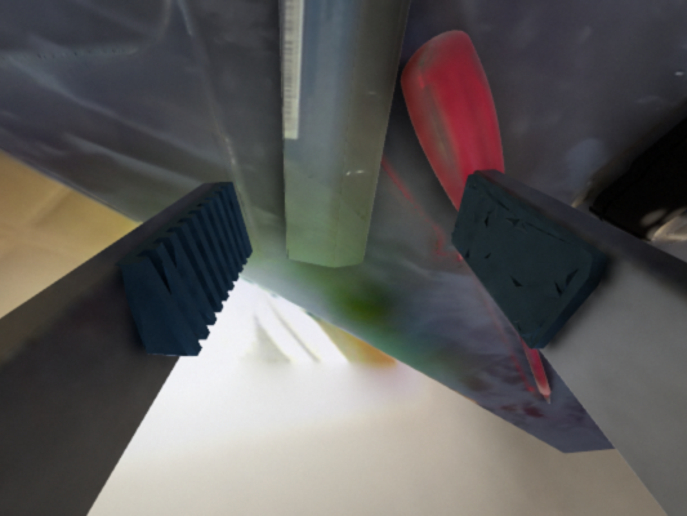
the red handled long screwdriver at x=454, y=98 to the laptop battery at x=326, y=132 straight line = 0.05 m
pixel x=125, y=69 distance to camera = 0.12 m
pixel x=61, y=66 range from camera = 0.13 m
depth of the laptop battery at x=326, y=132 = 0.11 m
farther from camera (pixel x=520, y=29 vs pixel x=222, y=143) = pixel x=222, y=143
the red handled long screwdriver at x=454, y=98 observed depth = 0.09 m
